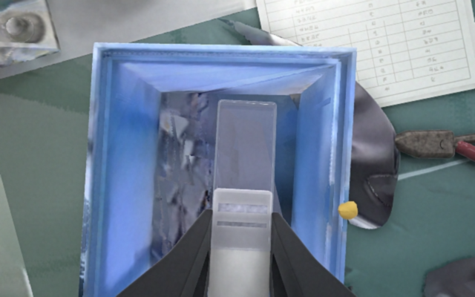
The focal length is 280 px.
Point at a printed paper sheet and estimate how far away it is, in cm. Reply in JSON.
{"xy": [404, 100], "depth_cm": 19.2}
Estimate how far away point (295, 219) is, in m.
0.179
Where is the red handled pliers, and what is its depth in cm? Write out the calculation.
Pixel: (433, 142)
Edge pixels: (434, 157), (436, 130)
Apparent size = sqrt((436 - 434)^2 + (157 - 130)^2) = 27 px
Physical size: about 1.9 cm
Distance = focal length * physical size / apparent size = 280 * 1.9 / 27 = 19.7 cm
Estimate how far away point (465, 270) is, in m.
0.191
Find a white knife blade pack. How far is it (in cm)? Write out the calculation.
Pixel: (243, 258)
Edge pixels: (212, 198), (273, 200)
Apparent size = sqrt((273 - 212)^2 + (200 - 198)^2) = 61 px
Physical size: about 2.2 cm
Distance = focal length * physical size / apparent size = 280 * 2.2 / 61 = 10.1 cm
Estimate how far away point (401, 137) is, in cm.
18.5
